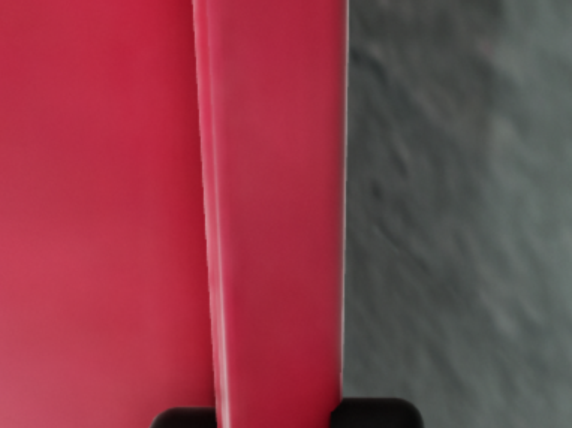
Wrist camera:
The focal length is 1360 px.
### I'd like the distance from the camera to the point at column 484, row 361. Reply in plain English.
Around 132 millimetres.

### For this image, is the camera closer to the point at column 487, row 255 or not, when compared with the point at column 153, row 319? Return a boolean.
False

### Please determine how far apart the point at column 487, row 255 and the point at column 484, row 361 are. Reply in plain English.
About 12 millimetres apart.

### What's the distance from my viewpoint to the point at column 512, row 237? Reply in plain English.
Depth: 121 millimetres.

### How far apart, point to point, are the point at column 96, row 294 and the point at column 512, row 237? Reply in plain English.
The distance is about 40 millimetres.

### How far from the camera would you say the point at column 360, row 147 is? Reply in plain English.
Maybe 144 millimetres.

